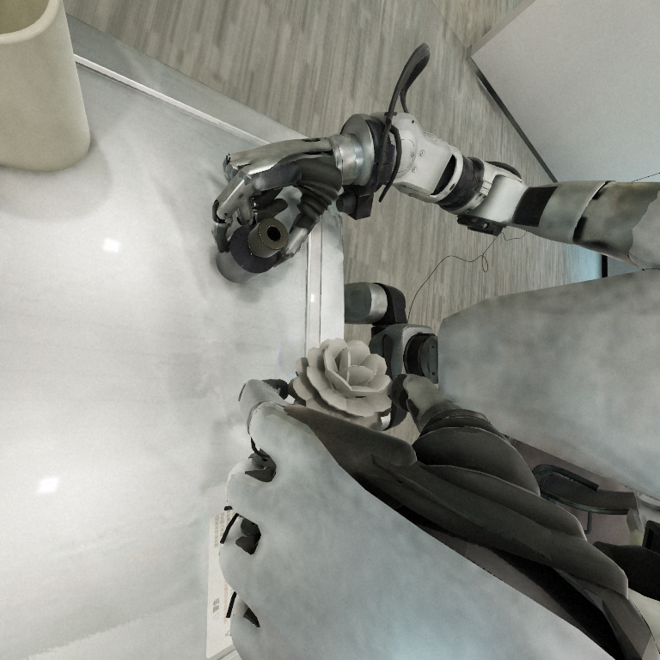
depth to the point at <394, 314> - 55.5 centimetres.
the dark bottle seen at <253, 243> z distance from camera - 20.4 centimetres.
Euclidean the dark bottle seen at <253, 243>–the point at <314, 473> - 18.1 centimetres.
the point at <112, 493> to the point at <219, 495> dist - 8.6 centimetres.
